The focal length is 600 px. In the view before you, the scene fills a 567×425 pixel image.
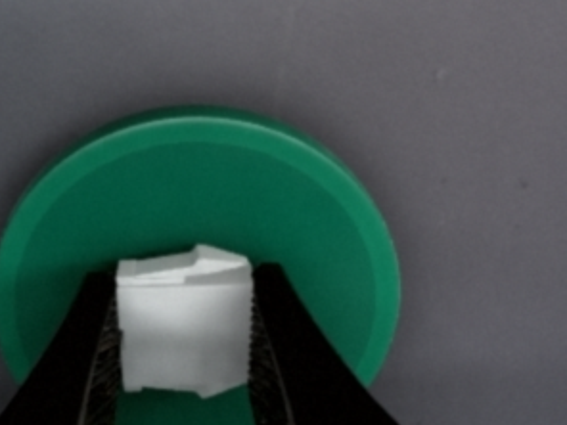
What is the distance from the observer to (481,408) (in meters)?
0.160

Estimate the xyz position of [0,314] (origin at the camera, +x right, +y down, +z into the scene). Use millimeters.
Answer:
(-60, 22, 118)

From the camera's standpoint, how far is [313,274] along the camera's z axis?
127 mm

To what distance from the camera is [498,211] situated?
139mm

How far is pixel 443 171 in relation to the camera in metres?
0.133

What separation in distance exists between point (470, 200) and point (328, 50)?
0.045 meters

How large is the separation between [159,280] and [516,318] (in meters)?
0.086

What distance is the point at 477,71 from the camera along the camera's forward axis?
0.126 meters

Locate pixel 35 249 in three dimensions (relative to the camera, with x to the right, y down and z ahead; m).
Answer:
(-0.050, 0.008, 0.114)

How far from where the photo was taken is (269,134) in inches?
4.46

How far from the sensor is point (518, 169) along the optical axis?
13.6cm

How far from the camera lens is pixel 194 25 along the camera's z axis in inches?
4.39

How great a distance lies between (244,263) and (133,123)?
34 mm

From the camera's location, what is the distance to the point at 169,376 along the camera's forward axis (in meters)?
0.116

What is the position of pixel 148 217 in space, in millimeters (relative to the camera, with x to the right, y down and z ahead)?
(-27, 1, 116)

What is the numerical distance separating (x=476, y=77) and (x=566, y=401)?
85 mm
